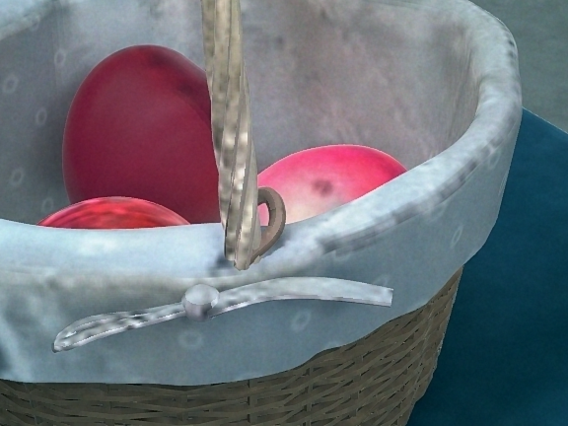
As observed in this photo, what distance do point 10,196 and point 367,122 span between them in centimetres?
14.1

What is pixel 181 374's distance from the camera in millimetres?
567

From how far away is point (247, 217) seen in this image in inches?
21.16

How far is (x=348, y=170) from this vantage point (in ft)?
2.112

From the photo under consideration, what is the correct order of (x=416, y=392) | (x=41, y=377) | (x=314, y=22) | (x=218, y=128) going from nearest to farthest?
(x=218, y=128) < (x=41, y=377) < (x=416, y=392) < (x=314, y=22)

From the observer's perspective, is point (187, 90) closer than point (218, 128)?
No

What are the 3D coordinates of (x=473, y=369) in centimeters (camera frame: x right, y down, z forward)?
(7.0, 5.7, 67.6)

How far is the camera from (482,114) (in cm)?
60.9

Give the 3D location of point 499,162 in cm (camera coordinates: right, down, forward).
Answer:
(7.1, -1.7, 60.5)

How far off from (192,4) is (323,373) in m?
0.184

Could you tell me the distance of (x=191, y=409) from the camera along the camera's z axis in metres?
0.581

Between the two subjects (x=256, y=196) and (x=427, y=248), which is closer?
(x=256, y=196)

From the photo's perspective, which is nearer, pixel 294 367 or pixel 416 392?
pixel 294 367

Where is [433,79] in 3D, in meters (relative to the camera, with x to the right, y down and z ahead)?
(0.056, -0.050, 0.685)

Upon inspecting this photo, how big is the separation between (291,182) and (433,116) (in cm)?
7.4

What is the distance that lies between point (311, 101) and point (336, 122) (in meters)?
0.014

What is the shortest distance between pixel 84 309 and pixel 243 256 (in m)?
0.051

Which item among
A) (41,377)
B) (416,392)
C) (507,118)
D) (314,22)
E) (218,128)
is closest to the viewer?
(218,128)

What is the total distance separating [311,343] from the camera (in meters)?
0.575

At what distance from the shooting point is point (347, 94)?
0.706 m

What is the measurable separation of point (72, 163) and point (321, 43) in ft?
0.350

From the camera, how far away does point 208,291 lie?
0.538 m

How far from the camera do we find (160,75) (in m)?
0.674
